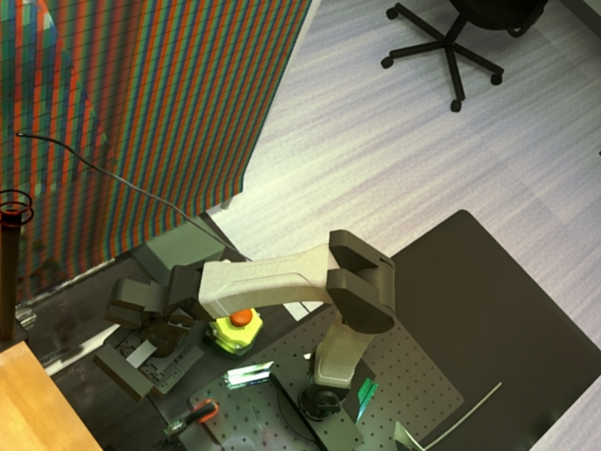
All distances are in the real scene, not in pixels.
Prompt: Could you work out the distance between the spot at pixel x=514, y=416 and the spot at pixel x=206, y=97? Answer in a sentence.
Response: In the real scene, the spot at pixel x=514, y=416 and the spot at pixel x=206, y=97 are separated by 1.05 meters, point to point.

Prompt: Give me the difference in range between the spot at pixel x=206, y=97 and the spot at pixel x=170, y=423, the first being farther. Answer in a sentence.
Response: Measured from the camera, the spot at pixel x=206, y=97 sits behind the spot at pixel x=170, y=423 by 0.63 meters.

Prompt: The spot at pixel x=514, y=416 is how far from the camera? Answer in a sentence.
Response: Along the camera's viewing axis, the spot at pixel x=514, y=416 is 1.49 meters out.

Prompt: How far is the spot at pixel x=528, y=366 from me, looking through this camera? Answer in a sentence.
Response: The camera sees the spot at pixel x=528, y=366 at a depth of 1.57 meters.

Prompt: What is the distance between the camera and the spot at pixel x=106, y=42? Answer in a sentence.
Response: The depth of the spot at pixel x=106, y=42 is 1.46 meters.

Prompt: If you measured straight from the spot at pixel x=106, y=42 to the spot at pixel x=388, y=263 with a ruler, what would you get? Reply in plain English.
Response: Straight-line distance, the spot at pixel x=106, y=42 to the spot at pixel x=388, y=263: 0.79 meters.

